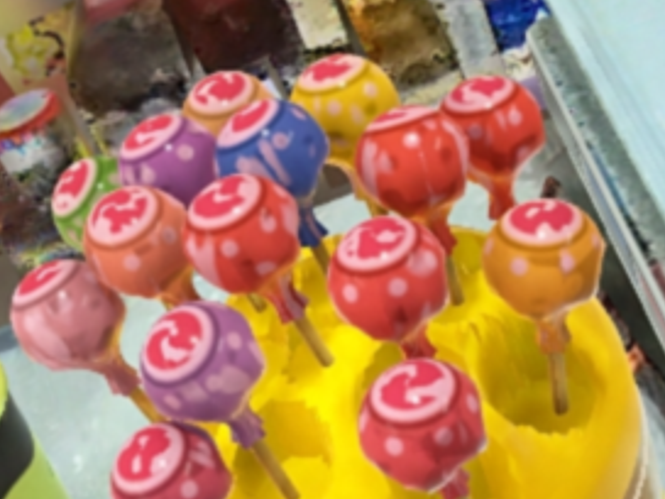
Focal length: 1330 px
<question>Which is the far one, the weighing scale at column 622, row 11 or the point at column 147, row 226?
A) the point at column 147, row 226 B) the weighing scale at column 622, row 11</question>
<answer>B</answer>
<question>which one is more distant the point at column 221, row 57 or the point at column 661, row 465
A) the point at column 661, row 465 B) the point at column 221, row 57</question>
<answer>B</answer>
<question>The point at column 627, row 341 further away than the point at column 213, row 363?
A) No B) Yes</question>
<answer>B</answer>
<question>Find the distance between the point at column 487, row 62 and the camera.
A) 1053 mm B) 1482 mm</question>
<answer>B</answer>
